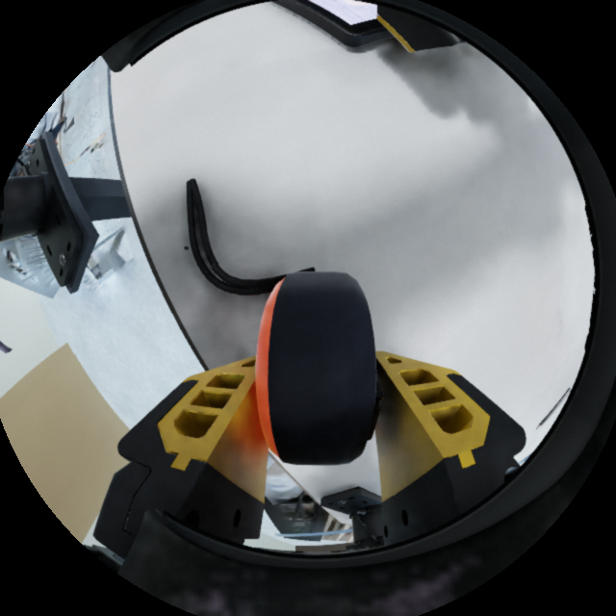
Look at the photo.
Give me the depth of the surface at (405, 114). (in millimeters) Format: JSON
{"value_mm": 97}
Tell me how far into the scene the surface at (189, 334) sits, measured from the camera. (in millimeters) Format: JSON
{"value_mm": 157}
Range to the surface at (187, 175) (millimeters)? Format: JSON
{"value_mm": 115}
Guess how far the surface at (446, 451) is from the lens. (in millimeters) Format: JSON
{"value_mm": 33}
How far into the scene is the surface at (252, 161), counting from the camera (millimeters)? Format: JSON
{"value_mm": 113}
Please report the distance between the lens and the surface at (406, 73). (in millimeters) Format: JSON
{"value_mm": 82}
